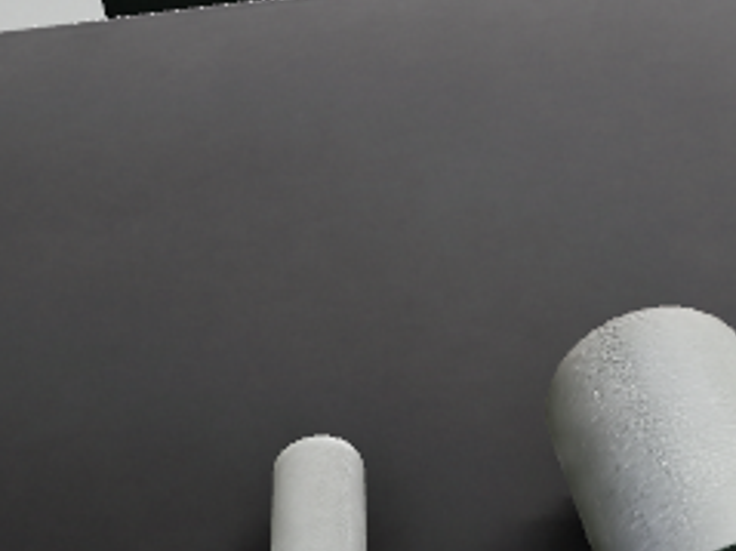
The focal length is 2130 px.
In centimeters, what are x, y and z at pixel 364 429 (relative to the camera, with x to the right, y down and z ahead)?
(-0.1, 2.7, 37.3)

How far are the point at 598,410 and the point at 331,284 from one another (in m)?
0.103

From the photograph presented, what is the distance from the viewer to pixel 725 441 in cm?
30.3

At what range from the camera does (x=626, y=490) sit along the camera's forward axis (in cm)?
30.5

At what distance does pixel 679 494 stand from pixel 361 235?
5.55 inches

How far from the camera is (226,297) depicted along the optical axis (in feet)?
1.362

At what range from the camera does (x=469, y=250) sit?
0.413 meters

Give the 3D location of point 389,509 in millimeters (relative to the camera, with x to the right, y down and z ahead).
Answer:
(4, 39, 354)

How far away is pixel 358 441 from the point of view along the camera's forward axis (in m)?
0.371

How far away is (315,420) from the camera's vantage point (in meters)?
0.378

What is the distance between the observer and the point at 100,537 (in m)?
0.362

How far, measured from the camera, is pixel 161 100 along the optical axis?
0.485 meters

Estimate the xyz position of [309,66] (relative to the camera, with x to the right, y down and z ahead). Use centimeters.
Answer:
(-1.3, -4.7, 48.6)

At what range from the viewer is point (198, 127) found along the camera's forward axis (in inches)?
18.57
